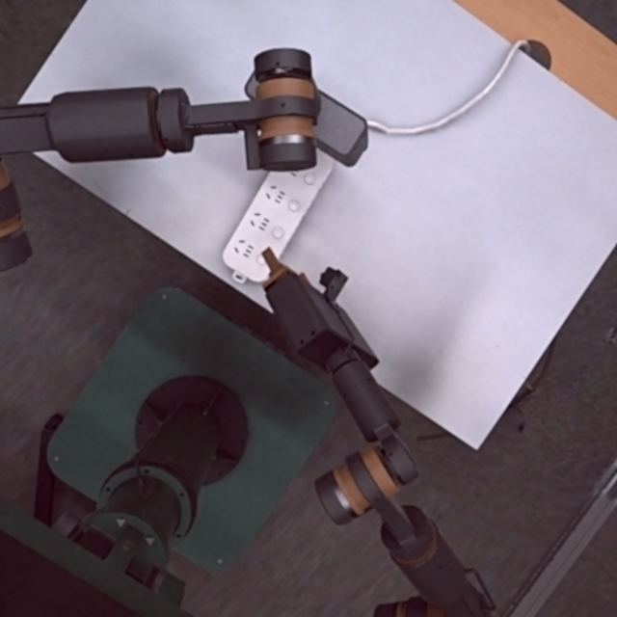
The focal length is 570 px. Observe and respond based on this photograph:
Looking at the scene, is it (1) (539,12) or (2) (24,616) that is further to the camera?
(1) (539,12)

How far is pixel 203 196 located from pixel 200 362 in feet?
1.82

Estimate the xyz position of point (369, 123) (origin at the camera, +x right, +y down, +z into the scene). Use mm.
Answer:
(85, -255, 785)

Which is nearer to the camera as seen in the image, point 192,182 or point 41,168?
point 192,182

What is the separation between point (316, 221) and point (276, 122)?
0.32m

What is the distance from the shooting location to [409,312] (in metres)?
0.81

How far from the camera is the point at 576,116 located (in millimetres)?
811

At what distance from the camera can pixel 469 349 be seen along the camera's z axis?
2.688 ft

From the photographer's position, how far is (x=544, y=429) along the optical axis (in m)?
1.56

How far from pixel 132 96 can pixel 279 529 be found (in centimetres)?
131.1

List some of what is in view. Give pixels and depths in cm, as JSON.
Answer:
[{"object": "white power cord", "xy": [482, 93], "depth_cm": 77.4}]

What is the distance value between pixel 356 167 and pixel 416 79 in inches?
5.89

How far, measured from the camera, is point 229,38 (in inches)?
30.82

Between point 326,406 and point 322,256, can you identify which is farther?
point 326,406

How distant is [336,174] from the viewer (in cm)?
79.9

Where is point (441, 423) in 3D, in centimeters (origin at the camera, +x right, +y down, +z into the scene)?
(19.1, 16.6, 81.9)

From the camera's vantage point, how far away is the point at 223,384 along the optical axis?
1266 millimetres

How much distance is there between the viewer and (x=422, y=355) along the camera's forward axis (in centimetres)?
81.6
